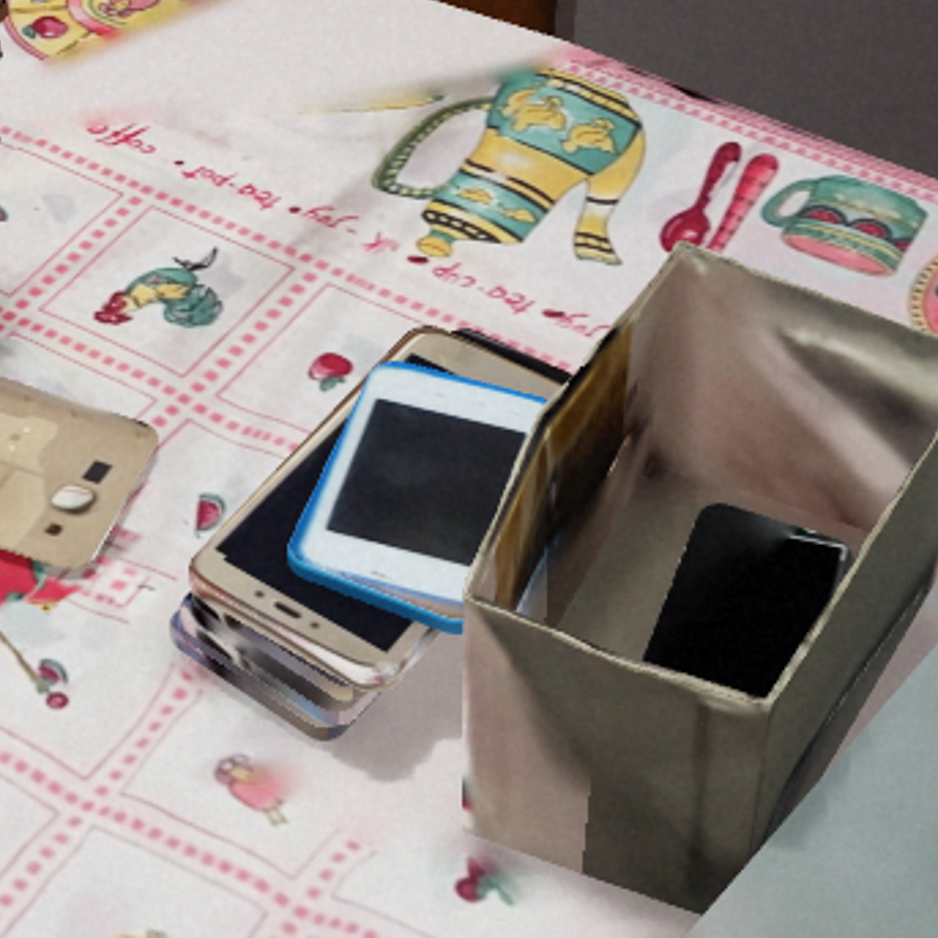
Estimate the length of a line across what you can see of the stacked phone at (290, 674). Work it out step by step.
Actual span ≈ 6.9 cm
Edge pixels: (180, 615), (360, 713)
Span in the image = √((360 − 180)² + (713 − 615)²) = 205 px
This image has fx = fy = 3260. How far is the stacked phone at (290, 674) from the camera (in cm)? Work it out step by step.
Distance = focal length × actual span ÷ span in the image = 3260 × 6.9 ÷ 205 = 109.7 cm
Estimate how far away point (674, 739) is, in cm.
93.4
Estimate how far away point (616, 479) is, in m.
1.08
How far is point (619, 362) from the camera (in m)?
1.04
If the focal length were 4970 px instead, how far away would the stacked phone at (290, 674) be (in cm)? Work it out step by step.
Distance = focal length × actual span ÷ span in the image = 4970 × 6.9 ÷ 205 = 167.3 cm
